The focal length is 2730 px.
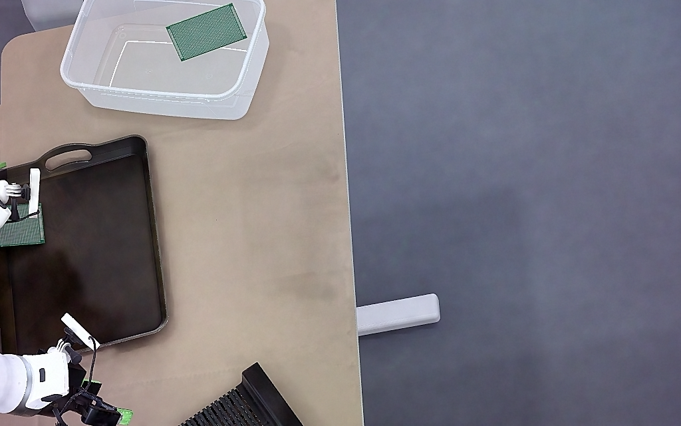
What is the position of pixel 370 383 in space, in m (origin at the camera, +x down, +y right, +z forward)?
(0.329, 0.059, 5.281)

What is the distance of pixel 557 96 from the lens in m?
5.52

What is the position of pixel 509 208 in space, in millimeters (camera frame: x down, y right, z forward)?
(-10, 334, 5410)

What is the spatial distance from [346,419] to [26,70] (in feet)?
3.11

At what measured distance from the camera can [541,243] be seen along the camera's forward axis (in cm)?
534.8

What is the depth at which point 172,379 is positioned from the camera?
433.5 cm

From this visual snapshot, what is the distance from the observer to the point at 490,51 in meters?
5.62

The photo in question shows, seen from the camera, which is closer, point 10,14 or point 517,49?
point 517,49

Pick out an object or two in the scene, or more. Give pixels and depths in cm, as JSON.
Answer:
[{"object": "green pcb", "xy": [204, 28], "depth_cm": 462.0}, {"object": "black pcb rack", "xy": [271, 401], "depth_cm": 420.7}]

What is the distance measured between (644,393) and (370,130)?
859 mm

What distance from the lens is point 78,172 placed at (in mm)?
4592

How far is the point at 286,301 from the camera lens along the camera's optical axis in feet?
14.30

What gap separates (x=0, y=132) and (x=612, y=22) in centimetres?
147.3

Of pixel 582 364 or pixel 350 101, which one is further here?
pixel 350 101

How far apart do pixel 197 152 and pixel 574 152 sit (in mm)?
1131

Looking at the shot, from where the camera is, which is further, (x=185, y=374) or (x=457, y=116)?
(x=457, y=116)

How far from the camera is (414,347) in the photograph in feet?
17.38

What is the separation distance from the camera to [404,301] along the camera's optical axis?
530.9cm
